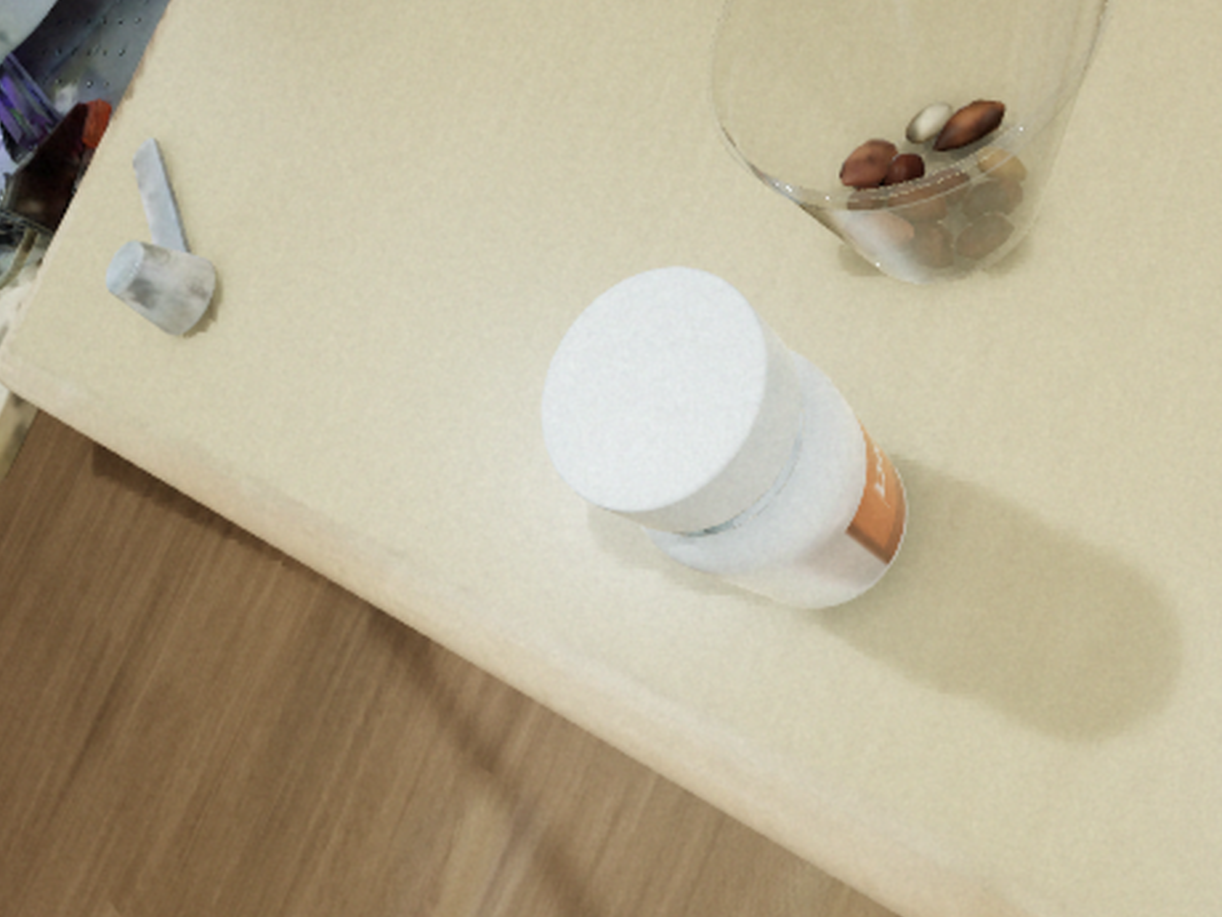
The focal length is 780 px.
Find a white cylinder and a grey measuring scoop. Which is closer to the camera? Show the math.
White cylinder: at (678, 421), depth ≈ 12.7 cm
Grey measuring scoop: at (160, 299), depth ≈ 35.6 cm
Compare the depths: 12.7 < 35.6
Answer: white cylinder
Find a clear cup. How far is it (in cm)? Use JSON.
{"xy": [968, 1], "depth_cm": 19.8}
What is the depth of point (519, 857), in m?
1.115
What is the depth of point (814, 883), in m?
0.939
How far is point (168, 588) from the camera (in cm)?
160.5
